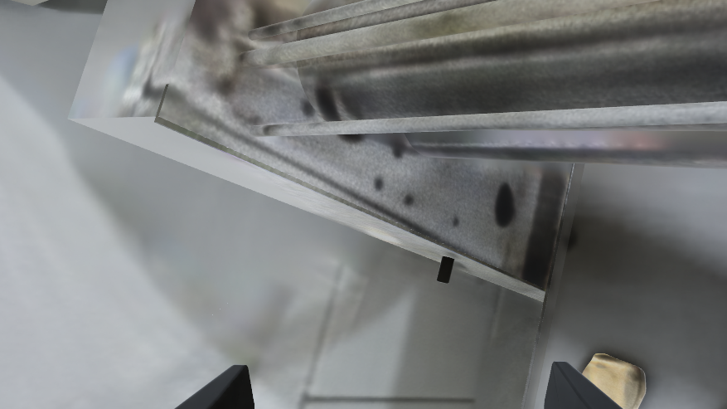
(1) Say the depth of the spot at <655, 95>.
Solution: approximately 137 mm
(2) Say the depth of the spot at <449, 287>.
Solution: approximately 648 mm
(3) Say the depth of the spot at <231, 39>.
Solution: approximately 204 mm
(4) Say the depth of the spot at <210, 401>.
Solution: approximately 94 mm
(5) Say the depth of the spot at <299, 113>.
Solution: approximately 229 mm
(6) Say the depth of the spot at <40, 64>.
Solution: approximately 313 mm
